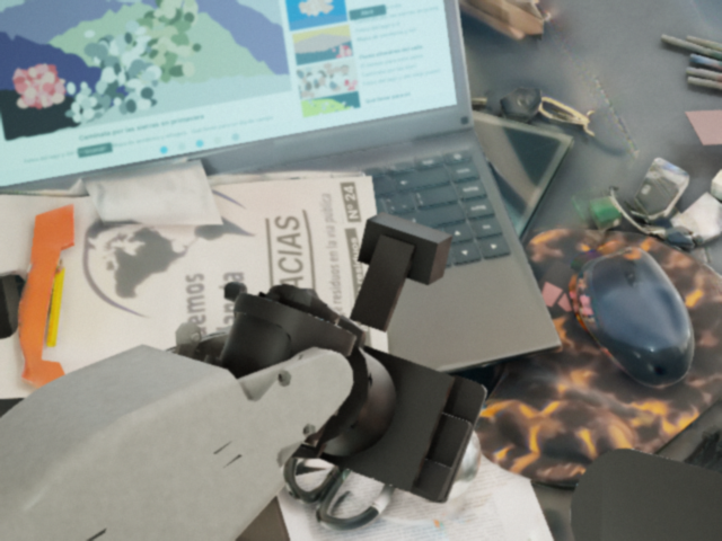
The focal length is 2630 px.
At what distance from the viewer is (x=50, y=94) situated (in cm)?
169.9

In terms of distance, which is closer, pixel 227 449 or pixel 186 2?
pixel 227 449

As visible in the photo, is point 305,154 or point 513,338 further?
point 305,154

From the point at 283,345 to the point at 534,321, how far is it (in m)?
0.406

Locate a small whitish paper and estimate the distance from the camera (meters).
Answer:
[157, 205], 1.691 meters

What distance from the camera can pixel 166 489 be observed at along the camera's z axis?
1.206 m

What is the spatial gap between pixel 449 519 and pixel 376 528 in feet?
0.144

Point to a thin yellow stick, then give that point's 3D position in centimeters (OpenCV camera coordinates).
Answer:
(58, 286), at (-19.0, 1.0, 164.9)

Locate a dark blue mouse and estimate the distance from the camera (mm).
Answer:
[627,327], 1628 mm

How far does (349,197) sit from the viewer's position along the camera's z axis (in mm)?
1711

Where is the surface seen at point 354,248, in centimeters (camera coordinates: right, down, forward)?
(-0.4, -1.4, 167.5)

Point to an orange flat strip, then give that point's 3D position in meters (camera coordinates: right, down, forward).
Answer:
[33, 306], at (-0.204, 0.022, 1.638)

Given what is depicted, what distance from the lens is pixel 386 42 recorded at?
5.689ft

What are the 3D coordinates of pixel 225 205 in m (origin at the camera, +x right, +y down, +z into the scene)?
(-0.088, -0.042, 1.703)

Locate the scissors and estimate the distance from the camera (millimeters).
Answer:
[355, 522], 1551 millimeters

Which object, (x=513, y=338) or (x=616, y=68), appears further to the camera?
(x=616, y=68)

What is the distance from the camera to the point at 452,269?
1671mm

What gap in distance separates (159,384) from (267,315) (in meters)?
0.072

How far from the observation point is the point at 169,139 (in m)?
1.723

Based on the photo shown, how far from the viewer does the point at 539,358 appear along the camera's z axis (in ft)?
5.398

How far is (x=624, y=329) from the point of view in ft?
5.343

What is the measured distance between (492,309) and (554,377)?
0.059 m
